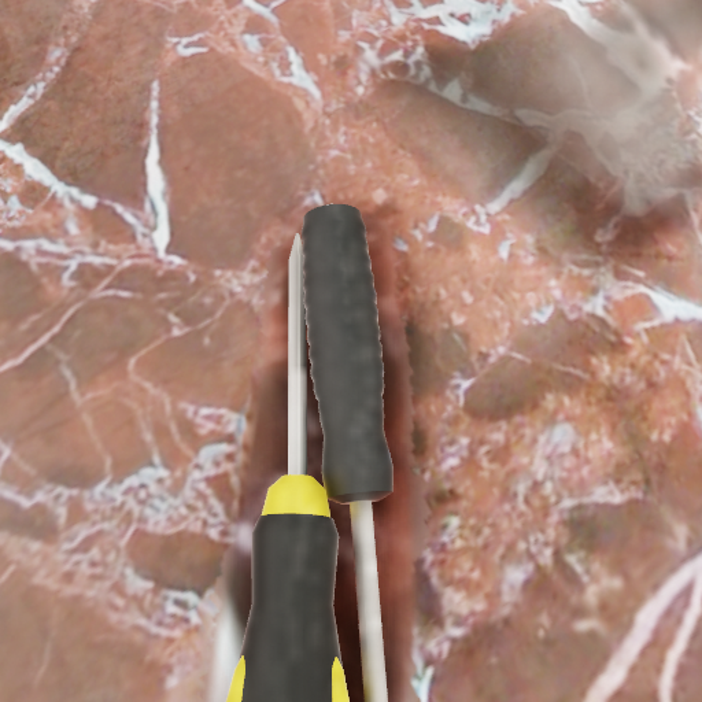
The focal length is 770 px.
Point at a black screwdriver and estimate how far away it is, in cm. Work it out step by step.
Pixel: (328, 284)
Edges: (322, 456), (389, 450)
Size in pixels = √((389 - 322)² + (456 - 450)²) = 67 px
Physical size ≈ 1.7 cm
Depth = focal length × physical size / size in pixels = 770 × 1.7 / 67 = 19.5 cm
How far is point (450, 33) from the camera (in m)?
0.240
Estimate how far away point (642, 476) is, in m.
0.197
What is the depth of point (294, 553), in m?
0.174
